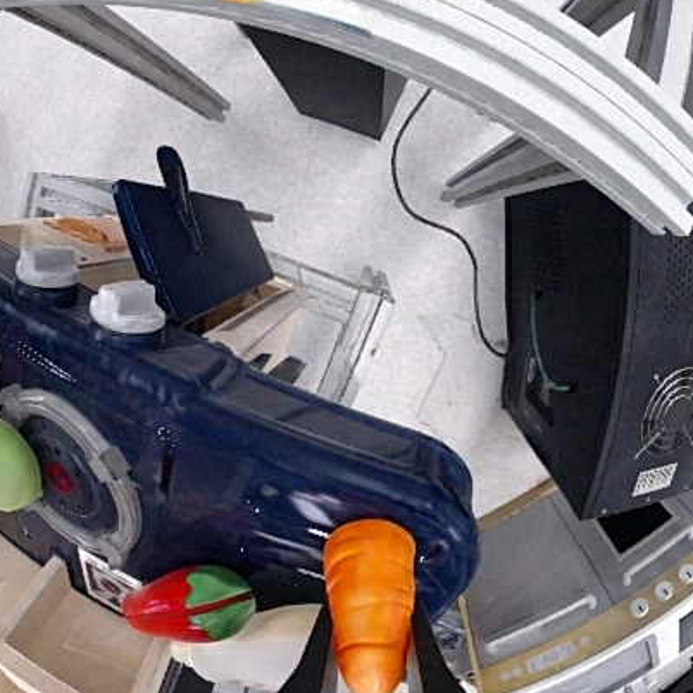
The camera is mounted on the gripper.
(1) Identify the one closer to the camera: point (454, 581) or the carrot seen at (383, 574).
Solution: the carrot seen at (383, 574)
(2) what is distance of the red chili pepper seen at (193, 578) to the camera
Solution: roughly 110 mm
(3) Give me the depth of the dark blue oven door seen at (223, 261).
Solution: roughly 218 mm
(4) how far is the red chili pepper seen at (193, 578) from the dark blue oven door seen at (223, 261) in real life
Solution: roughly 172 mm
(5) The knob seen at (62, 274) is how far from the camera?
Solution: roughly 115 mm
